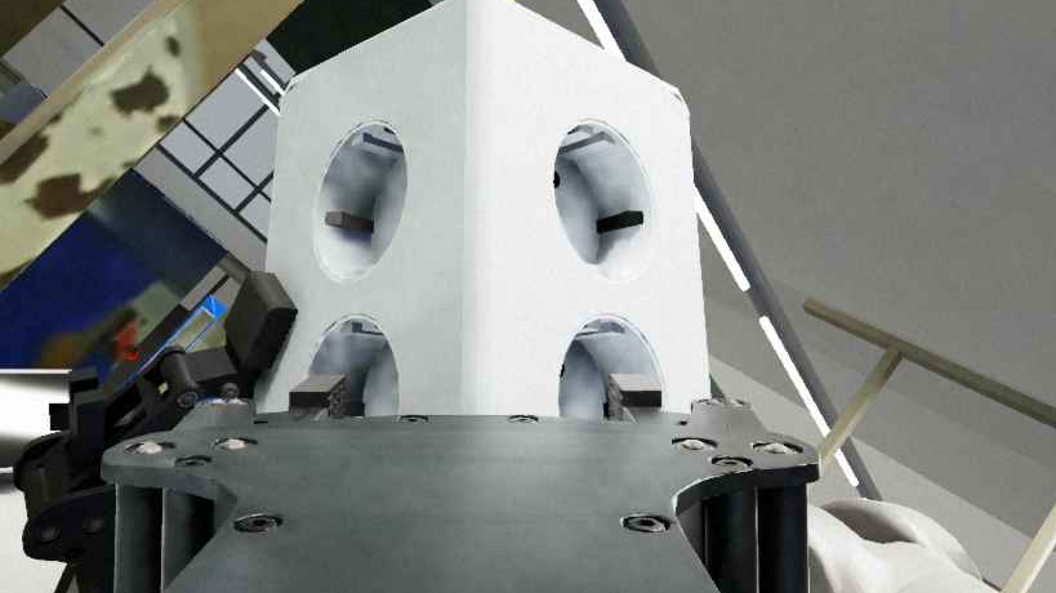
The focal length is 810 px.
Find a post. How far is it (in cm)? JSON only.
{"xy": [187, 23], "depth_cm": 38.1}
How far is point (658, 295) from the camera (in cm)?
20.2
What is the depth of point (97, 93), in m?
0.367
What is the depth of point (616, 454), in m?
0.100
